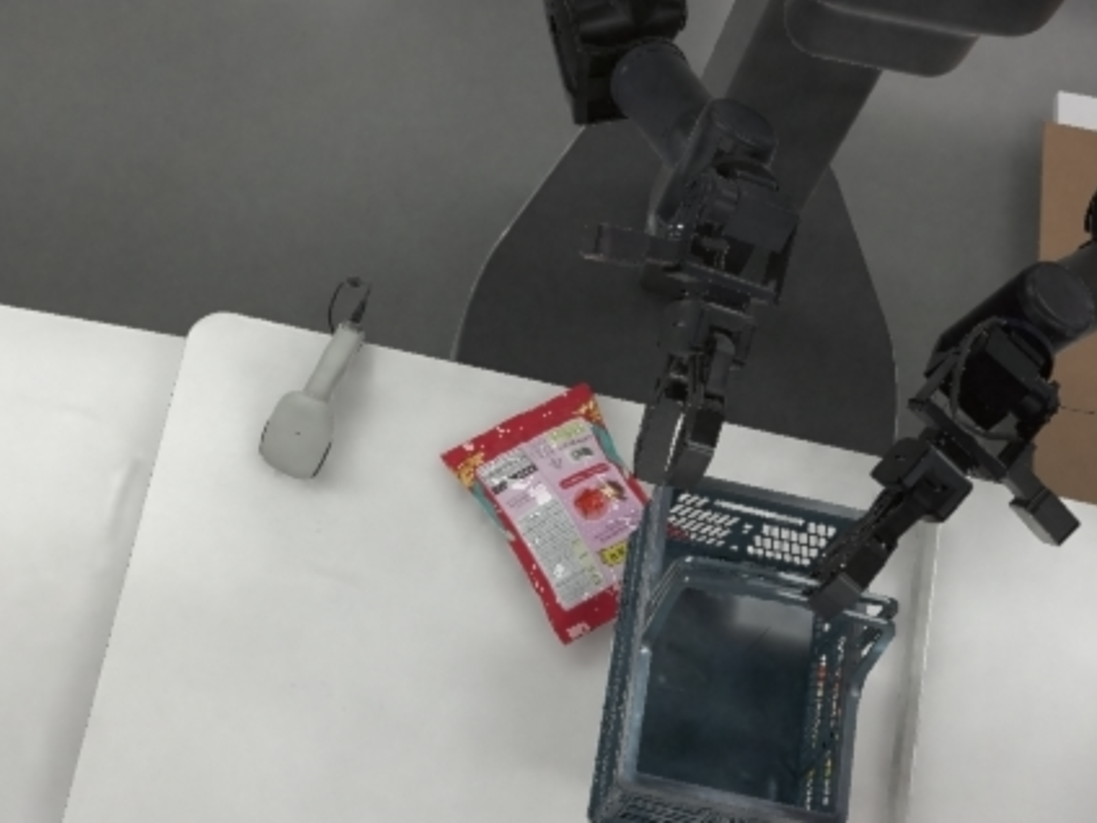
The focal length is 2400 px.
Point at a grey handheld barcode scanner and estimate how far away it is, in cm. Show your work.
Location: (293, 425)
Edges: (280, 471), (366, 300)
Size in pixels = sqrt((366 - 280)^2 + (471 - 300)^2) = 191 px
True size ≈ 20.6 cm
Distance = focal length * true size / size in pixels = 2400 * 20.6 / 191 = 258.8 cm
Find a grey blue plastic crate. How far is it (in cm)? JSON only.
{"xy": [710, 736], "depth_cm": 225.3}
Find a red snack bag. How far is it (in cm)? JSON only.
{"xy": [521, 482], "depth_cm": 240.8}
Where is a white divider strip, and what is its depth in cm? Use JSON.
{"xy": [914, 694], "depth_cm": 239.8}
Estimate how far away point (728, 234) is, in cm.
208.3
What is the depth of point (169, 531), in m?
2.389
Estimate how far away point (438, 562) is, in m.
2.416
